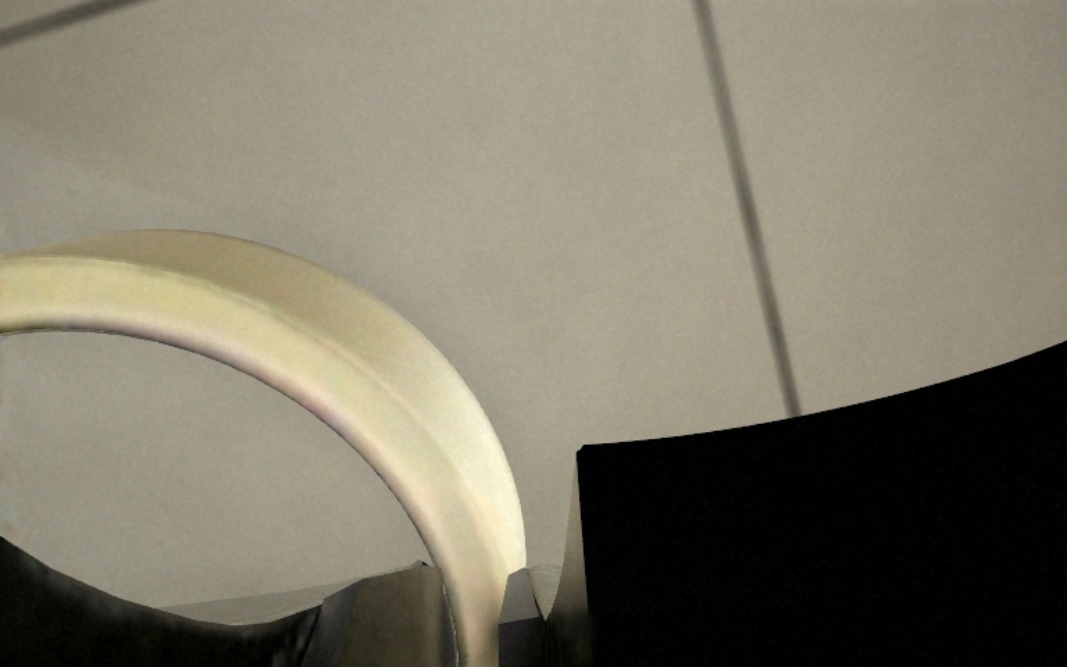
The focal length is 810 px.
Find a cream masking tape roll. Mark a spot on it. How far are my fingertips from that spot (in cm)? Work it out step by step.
Where the fingertips would meet: pixel (481, 557), depth ≈ 9.9 cm
Cream masking tape roll: pixel (425, 400), depth ≈ 8.7 cm
Forward = object depth - fingertip depth = 8.7 - 9.9 = -1.2 cm
Right of the fingertips ≈ -0.5 cm
Down from the fingertips ≈ -2.0 cm
Distance = sqrt(forward^2 + right^2 + down^2) = sqrt((-1.2)^2 + (-0.5)^2 + (-2.0)^2) = 2.4 cm
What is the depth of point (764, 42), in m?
0.146
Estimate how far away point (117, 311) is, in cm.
7.9
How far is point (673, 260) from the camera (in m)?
0.155
